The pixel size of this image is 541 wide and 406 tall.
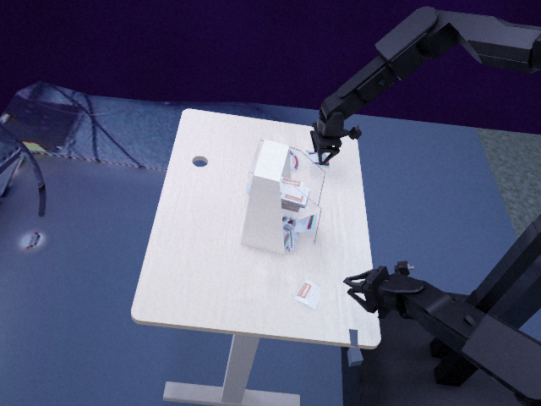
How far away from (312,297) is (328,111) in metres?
0.508

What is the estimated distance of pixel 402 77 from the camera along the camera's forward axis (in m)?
1.345

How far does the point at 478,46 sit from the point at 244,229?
717mm

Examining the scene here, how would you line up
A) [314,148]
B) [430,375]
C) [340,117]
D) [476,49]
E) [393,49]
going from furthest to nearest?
[430,375] > [314,148] > [340,117] > [393,49] > [476,49]

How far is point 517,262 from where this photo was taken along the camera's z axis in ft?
4.351

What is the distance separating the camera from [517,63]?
1136 mm

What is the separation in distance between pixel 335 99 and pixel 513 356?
0.833 m

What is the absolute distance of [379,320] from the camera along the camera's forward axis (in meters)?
1.801

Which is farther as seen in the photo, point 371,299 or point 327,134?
point 327,134

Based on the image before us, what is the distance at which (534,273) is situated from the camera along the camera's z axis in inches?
48.46

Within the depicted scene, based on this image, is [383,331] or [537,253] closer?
[537,253]

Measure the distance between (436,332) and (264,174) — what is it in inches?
19.86

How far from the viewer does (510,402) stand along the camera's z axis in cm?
166.5

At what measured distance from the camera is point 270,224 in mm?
1270

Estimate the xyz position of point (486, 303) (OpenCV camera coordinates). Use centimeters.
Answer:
(63.3, 29.4, 147.5)

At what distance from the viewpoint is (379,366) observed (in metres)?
1.680

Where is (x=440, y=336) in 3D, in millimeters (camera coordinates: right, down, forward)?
(318, 248, 939)
